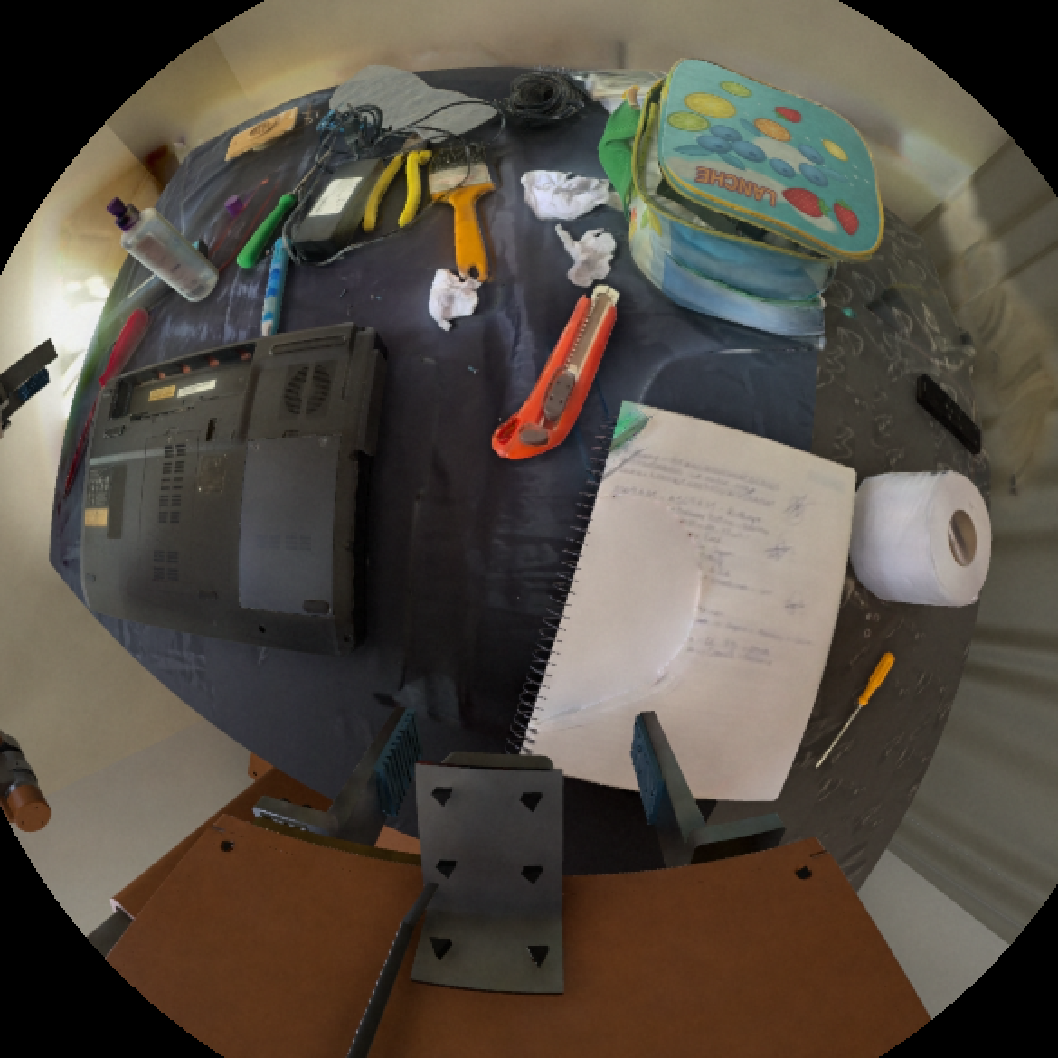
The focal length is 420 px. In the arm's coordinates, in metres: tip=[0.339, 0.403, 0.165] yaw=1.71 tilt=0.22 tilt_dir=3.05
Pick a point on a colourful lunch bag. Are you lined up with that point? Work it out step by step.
Colourful lunch bag: pixel (697, 116)
Spot straight below the gripper: (526, 658)
Offset right in the picture ~ 0.128 m
Offset up in the picture ~ 0.413 m
Picture right, in the arm's axes = (cos(yaw), sin(yaw)) = (cos(1.71), sin(1.71)) = (-0.139, 0.990)
Picture up, in the arm's axes = (-sin(yaw), cos(yaw)) = (-0.990, -0.139)
Move = offset right * picture right + offset up * picture up = 0.128 * (-0.139, 0.990) + 0.413 * (-0.990, -0.139) = (-0.427, 0.069) m
Goal = tip + move = (0.339, 0.403) + (-0.427, 0.069) = (-0.088, 0.472) m
Distance to move = sqrt((-0.427)**2 + 0.069**2) = 0.433 m
Lined up (within 0.02 m)? 0.433 >= 0.02, so no
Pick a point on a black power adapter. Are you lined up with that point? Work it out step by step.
Black power adapter: pixel (319, 237)
Spot straight below the gripper: (526, 658)
Offset right in the picture ~ -0.196 m
Offset up in the picture ~ 0.365 m
Picture right, in the arm's axes = (cos(yaw), sin(yaw)) = (cos(1.71), sin(1.71)) = (-0.139, 0.990)
Picture up, in the arm's axes = (-sin(yaw), cos(yaw)) = (-0.990, -0.139)
Move = offset right * picture right + offset up * picture up = -0.196 * (-0.139, 0.990) + 0.365 * (-0.990, -0.139) = (-0.334, -0.245) m
Goal = tip + move = (0.339, 0.403) + (-0.334, -0.245) = (0.005, 0.158) m
Distance to move = sqrt((-0.334)**2 + (-0.245)**2) = 0.414 m
Lined up (within 0.02 m)? 0.414 >= 0.02, so no
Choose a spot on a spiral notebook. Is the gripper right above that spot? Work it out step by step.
Spiral notebook: pixel (706, 597)
Spot straight below the gripper: (526, 658)
Offset right in the picture ~ 0.126 m
Offset up in the picture ~ 0.046 m
Picture right, in the arm's axes = (cos(yaw), sin(yaw)) = (cos(1.71), sin(1.71)) = (-0.139, 0.990)
Picture up, in the arm's axes = (-sin(yaw), cos(yaw)) = (-0.990, -0.139)
Move = offset right * picture right + offset up * picture up = 0.126 * (-0.139, 0.990) + 0.046 * (-0.990, -0.139) = (-0.063, 0.118) m
Goal = tip + move = (0.339, 0.403) + (-0.063, 0.118) = (0.276, 0.521) m
Distance to move = sqrt((-0.063)**2 + 0.118**2) = 0.134 m
Lined up (within 0.02 m)? 0.134 >= 0.02, so no
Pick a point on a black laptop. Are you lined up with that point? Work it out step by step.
Black laptop: pixel (145, 483)
Spot straight below the gripper: (526, 658)
Offset right in the picture ~ -0.346 m
Offset up in the picture ~ 0.136 m
Picture right, in the arm's axes = (cos(yaw), sin(yaw)) = (cos(1.71), sin(1.71)) = (-0.139, 0.990)
Picture up, in the arm's axes = (-sin(yaw), cos(yaw)) = (-0.990, -0.139)
Move = offset right * picture right + offset up * picture up = -0.346 * (-0.139, 0.990) + 0.136 * (-0.990, -0.139) = (-0.087, -0.361) m
Goal = tip + move = (0.339, 0.403) + (-0.087, -0.361) = (0.252, 0.042) m
Distance to move = sqrt((-0.087)**2 + (-0.361)**2) = 0.371 m
Lined up (within 0.02 m)? 0.371 >= 0.02, so no
